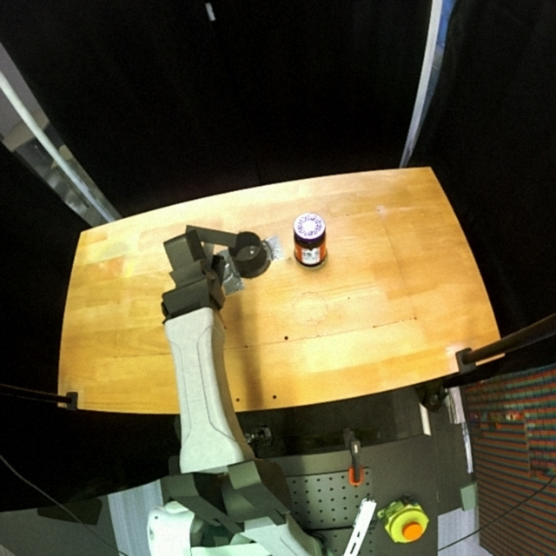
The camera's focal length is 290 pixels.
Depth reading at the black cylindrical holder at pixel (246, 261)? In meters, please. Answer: 0.637
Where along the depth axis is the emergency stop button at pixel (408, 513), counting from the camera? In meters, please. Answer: 0.387
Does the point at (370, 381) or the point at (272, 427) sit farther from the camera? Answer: point at (272, 427)
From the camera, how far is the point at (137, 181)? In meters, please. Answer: 1.034
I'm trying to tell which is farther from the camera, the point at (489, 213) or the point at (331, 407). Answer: point at (331, 407)
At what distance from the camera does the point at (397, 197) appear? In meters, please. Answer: 0.737
